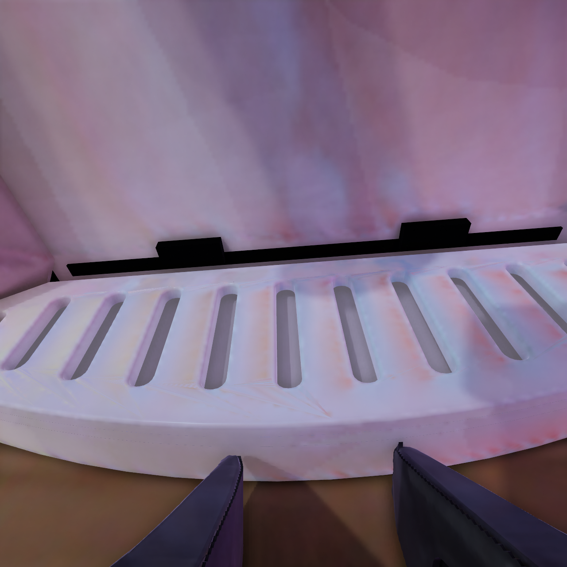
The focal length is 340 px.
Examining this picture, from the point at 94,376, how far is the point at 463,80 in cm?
11.5

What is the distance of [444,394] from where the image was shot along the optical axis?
6.9 cm

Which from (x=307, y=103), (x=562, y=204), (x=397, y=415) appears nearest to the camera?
(x=397, y=415)

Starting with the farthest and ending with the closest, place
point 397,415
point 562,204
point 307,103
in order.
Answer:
point 562,204
point 307,103
point 397,415

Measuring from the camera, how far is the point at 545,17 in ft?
0.253

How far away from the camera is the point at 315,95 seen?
8.6 cm

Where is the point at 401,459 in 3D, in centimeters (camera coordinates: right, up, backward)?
(2.2, -3.3, -6.4)

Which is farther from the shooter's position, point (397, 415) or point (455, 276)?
point (455, 276)

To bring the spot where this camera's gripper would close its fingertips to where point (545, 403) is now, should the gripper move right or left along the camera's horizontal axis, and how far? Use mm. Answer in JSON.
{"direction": "right", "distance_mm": 46}

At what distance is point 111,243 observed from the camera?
0.113 metres

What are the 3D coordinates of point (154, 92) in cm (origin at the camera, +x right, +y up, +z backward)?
(-3.2, 4.8, -8.5)

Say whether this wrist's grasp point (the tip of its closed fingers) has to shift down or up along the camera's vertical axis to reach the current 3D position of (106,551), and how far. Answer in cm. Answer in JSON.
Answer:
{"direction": "down", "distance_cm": 1.7}

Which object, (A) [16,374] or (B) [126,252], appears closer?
(A) [16,374]

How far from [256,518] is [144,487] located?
0.029 metres

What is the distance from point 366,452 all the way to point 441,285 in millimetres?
50

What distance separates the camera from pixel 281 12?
0.075 meters

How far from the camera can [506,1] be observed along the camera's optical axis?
0.075 meters

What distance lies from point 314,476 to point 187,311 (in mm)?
53

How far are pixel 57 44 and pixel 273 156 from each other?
5.5 cm

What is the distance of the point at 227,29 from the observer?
3.03 inches

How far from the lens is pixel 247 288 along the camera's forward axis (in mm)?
101

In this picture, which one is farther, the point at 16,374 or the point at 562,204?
the point at 562,204

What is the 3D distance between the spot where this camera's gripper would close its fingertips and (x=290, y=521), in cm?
1.4

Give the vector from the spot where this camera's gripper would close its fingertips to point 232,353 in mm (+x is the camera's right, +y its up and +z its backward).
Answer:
(-20, 24, -10)

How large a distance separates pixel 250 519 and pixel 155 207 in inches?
3.45

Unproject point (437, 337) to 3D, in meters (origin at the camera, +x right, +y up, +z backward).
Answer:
(0.038, -0.013, -0.084)

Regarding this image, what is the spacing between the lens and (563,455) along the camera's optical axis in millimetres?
82
